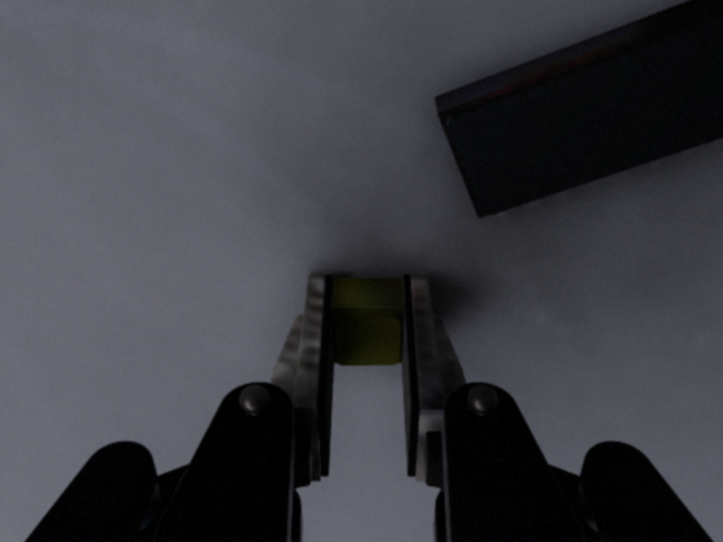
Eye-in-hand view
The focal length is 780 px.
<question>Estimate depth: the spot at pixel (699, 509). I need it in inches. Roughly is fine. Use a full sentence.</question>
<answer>In this image, the depth of the spot at pixel (699, 509) is roughly 8in.</answer>
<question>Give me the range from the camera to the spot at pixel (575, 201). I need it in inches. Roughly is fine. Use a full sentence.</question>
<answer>The spot at pixel (575, 201) sits 6in from the camera.</answer>
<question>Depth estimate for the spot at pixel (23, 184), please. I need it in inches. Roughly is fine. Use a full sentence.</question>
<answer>The range from the camera to the spot at pixel (23, 184) is 6in.</answer>
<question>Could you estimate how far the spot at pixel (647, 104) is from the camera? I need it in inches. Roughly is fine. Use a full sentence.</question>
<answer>Seen from the camera, the spot at pixel (647, 104) lies at a depth of 5in.</answer>
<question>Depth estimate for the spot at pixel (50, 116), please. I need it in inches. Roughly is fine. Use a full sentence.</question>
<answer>The camera is separated from the spot at pixel (50, 116) by 6in.</answer>
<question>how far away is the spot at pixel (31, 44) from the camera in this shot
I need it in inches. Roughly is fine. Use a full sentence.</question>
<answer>In this image, the depth of the spot at pixel (31, 44) is roughly 5in.</answer>
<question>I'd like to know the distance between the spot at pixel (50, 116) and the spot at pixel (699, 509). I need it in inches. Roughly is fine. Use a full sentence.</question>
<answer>Measured point to point, the spot at pixel (50, 116) and the spot at pixel (699, 509) are 7in apart.</answer>
